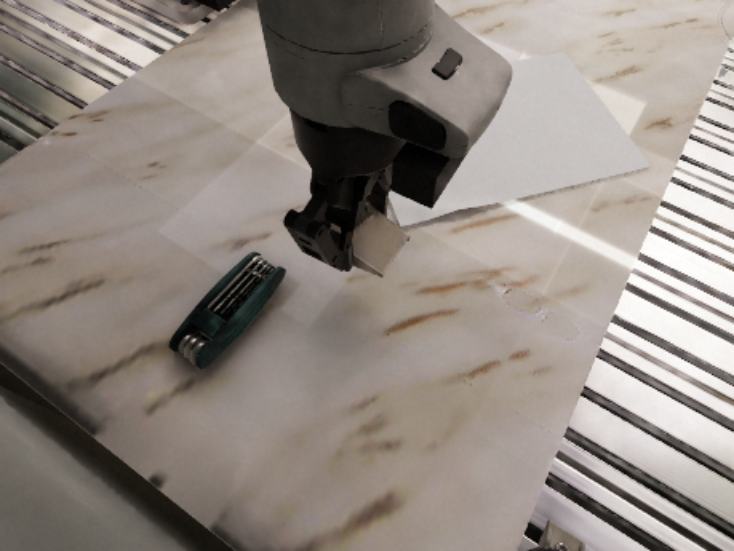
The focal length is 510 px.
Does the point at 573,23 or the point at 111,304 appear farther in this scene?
the point at 573,23

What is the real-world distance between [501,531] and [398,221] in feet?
0.934

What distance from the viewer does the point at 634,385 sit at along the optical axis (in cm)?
42.9

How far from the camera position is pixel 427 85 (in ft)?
0.792

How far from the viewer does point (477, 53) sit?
10.16 inches

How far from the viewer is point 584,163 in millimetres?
551

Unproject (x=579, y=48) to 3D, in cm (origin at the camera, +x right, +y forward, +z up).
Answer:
(28.6, 65.4, 30.5)

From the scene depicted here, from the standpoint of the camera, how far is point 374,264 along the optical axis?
42.0 centimetres

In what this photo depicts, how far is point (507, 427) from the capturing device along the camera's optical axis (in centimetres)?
41.5

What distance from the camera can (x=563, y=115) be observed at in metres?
0.588

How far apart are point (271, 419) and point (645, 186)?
1.477ft

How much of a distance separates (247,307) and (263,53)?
37.4 cm

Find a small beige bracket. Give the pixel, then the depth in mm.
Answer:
[374, 232], 426 mm

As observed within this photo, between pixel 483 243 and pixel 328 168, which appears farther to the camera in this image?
pixel 483 243

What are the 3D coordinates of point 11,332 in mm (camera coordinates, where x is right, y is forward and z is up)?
(-301, 466, -48)

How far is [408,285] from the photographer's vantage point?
481 millimetres

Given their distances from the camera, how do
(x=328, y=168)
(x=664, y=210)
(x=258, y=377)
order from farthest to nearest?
(x=664, y=210) > (x=258, y=377) > (x=328, y=168)

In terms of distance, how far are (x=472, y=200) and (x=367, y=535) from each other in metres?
0.322
